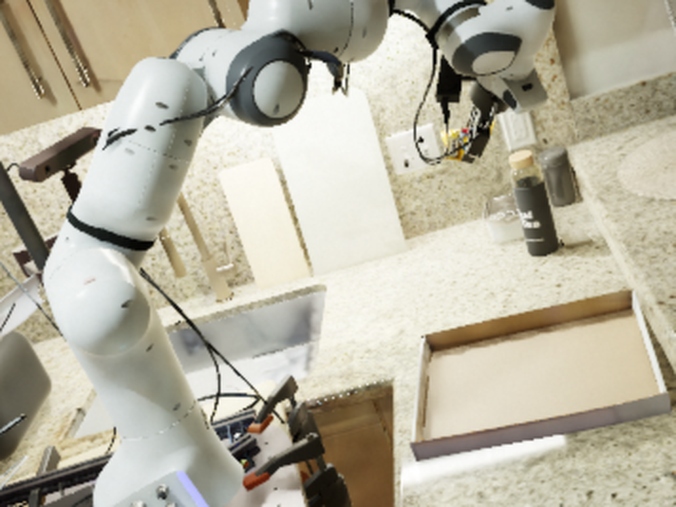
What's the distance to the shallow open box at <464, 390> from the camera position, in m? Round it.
The depth of the shallow open box at <464, 390> is 1.5 meters.

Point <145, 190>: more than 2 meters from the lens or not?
no

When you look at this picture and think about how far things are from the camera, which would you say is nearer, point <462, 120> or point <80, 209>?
When point <462, 120> and point <80, 209> are compared by distance to the camera, the closer is point <80, 209>.

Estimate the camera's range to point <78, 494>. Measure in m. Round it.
Along the camera's viewing axis, point <78, 494> is 1.4 meters out.

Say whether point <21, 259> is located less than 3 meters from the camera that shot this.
yes

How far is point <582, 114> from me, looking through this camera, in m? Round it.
Measured from the camera, point <582, 114> is 2.0 meters away.

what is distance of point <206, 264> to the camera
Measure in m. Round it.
Looking through the camera, point <206, 264> is about 2.2 meters away.

